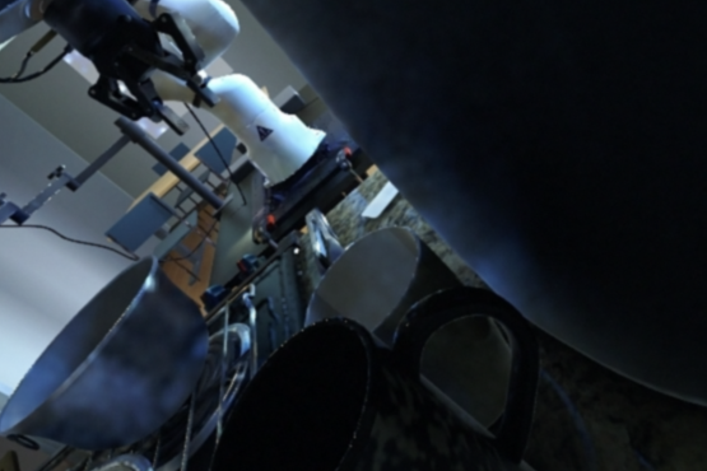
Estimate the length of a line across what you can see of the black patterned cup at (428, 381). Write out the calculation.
True size ≈ 13.1 cm
Edges: (249, 381), (538, 381)
Apparent size = 538 - 249 = 289 px
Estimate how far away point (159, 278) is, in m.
0.47
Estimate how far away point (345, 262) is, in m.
0.30
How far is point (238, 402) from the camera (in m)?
0.19
